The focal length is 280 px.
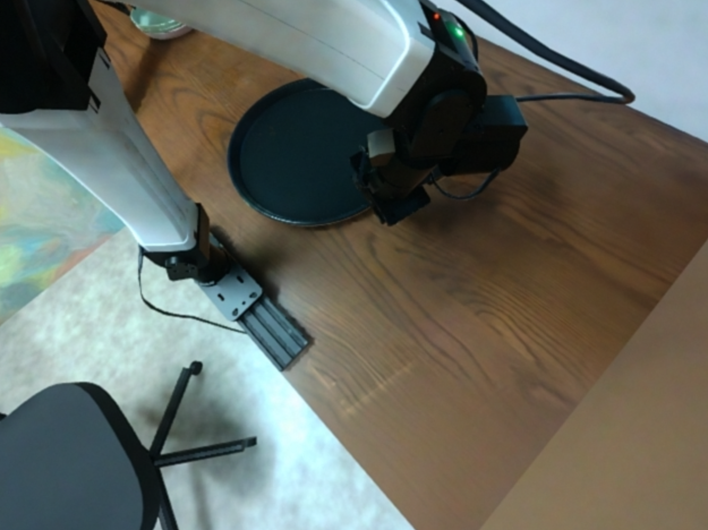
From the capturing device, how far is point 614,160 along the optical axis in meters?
0.515

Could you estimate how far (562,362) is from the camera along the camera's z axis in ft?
1.353

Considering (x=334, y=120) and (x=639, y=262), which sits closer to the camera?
(x=639, y=262)

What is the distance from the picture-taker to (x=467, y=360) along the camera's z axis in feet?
1.390

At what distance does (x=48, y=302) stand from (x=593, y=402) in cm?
201.6

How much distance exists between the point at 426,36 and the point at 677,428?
1.257 ft

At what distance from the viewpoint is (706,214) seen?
1.536ft

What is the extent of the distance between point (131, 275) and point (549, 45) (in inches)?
68.05

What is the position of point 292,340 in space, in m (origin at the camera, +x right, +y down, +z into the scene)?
(-0.095, 0.116, 0.437)

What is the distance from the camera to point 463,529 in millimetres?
359

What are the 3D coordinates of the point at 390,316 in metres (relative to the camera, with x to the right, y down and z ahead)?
(0.058, 0.082, 0.454)

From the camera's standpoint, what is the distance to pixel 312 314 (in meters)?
0.466

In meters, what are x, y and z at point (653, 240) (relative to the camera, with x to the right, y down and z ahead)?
(0.485, -0.040, 0.461)

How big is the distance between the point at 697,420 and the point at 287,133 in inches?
27.48

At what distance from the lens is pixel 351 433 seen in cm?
40.4

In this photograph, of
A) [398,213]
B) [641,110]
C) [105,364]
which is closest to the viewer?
[398,213]

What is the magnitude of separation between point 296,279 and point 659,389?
47.7 centimetres

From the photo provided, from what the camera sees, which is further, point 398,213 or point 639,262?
point 639,262

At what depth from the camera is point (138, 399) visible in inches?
45.58

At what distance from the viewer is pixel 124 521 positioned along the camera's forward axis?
2.007 ft

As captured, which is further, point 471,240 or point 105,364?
point 105,364

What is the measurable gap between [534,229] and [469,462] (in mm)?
374

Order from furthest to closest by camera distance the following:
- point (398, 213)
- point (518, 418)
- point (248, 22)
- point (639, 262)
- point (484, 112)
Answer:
1. point (639, 262)
2. point (518, 418)
3. point (398, 213)
4. point (484, 112)
5. point (248, 22)
